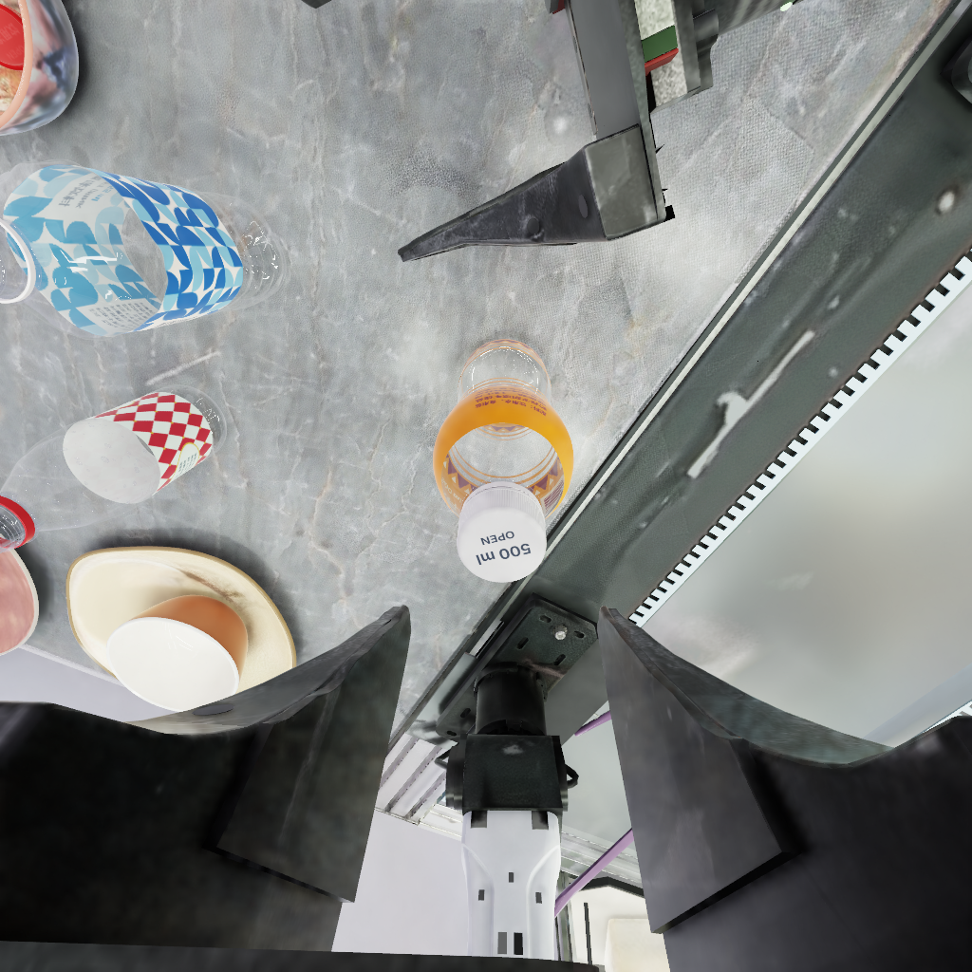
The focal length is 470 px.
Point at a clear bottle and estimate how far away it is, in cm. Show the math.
Location: (68, 488)
Edge pixels: (86, 418), (123, 513)
Apparent span = √((123 - 86)² + (513 - 418)²) = 102 px
True span ≈ 5.9 cm
Depth = focal length · true span / apparent span = 470 · 5.9 / 102 = 27.2 cm
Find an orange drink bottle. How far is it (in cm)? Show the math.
Location: (513, 391)
Edge pixels: (440, 428), (566, 429)
Apparent span = √((566 - 440)² + (429 - 428)²) = 126 px
True span ≈ 5.4 cm
Depth = focal length · true span / apparent span = 470 · 5.4 / 126 = 20.1 cm
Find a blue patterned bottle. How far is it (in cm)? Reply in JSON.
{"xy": [157, 273], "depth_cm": 19.7}
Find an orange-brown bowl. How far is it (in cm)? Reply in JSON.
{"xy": [171, 648], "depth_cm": 45.9}
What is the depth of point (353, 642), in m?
0.108
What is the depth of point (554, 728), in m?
0.487
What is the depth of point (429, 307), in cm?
33.0
